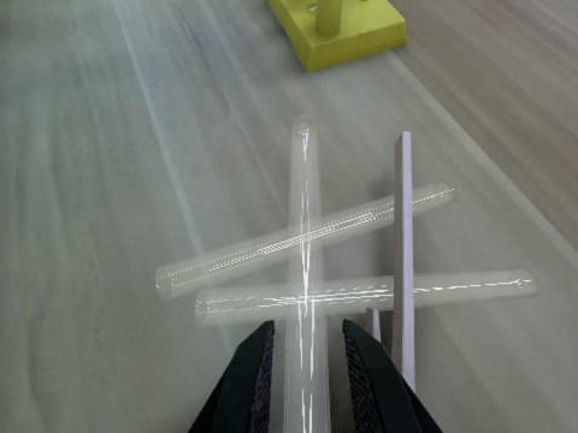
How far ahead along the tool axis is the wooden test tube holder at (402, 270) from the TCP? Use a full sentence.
Moving straight along its axis, the tool tip reaches the level of the wooden test tube holder at (402, 270) after 12 mm.
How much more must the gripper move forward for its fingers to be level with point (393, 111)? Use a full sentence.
The along-axis distance from the fingertips to point (393, 111) works out to 104 mm.
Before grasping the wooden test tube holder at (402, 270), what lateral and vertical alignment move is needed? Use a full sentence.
To face the wooden test tube holder at (402, 270) head-on, the hand should translate 38 mm to the right and 15 mm up.
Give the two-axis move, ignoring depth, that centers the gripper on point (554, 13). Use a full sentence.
The gripper is lined up with point (554, 13) once it moves 202 mm to the right and 147 mm up.
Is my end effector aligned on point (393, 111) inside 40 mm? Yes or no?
No.
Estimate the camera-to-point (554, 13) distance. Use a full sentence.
The camera is separated from point (554, 13) by 198 mm.
